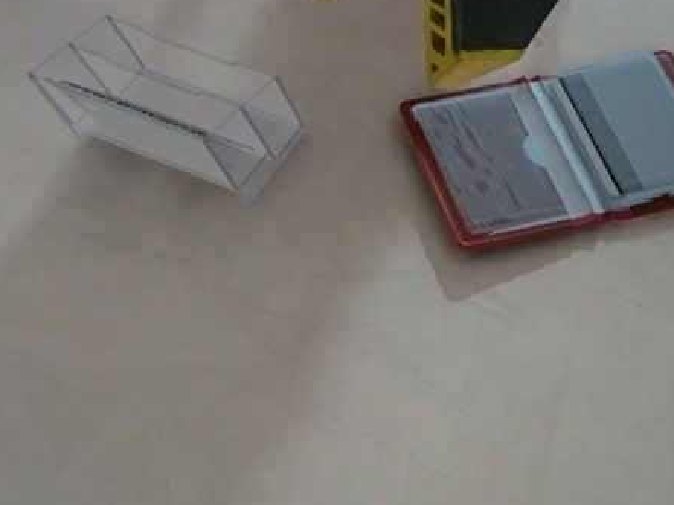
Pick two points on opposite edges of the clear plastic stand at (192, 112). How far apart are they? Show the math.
True size ≈ 12.6 cm
Endpoints: (48, 56), (289, 151)
Size in pixels = sqrt((289 - 48)^2 + (151 - 56)^2) = 259 px
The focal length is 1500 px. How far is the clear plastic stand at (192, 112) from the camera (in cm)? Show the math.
Distance from the camera = focal length * true size / size in pixels = 1500 * 12.6 / 259 = 73.0 cm
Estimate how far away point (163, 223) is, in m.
0.731
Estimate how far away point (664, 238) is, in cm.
70.6
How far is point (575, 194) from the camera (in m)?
0.720
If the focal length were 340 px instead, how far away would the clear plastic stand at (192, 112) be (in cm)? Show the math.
Distance from the camera = focal length * true size / size in pixels = 340 * 12.6 / 259 = 16.5 cm
